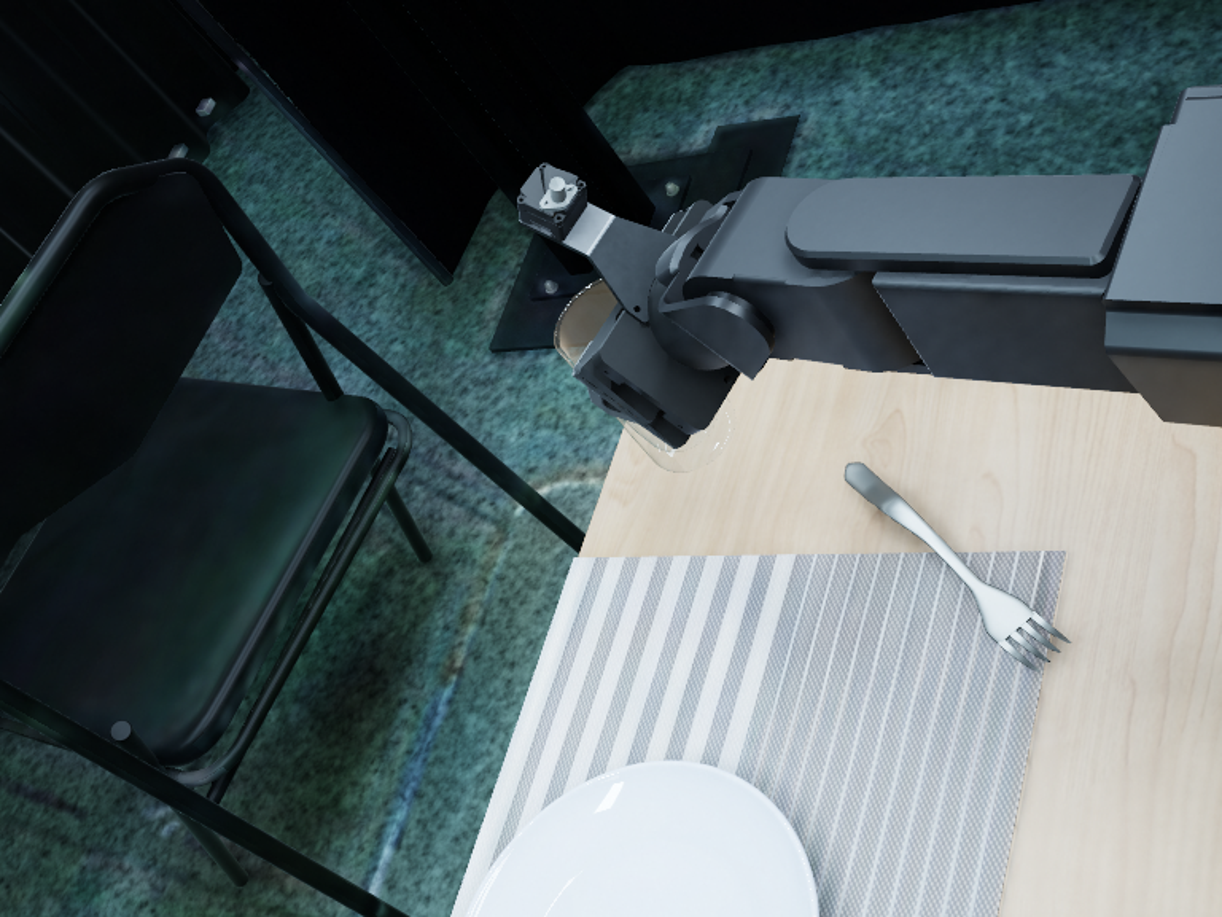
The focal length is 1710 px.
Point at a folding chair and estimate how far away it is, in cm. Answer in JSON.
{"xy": [113, 637], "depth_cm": 177.0}
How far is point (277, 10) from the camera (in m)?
2.253
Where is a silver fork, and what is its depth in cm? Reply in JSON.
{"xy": [998, 620], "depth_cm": 83.7}
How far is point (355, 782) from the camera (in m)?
2.042
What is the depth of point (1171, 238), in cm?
58.7
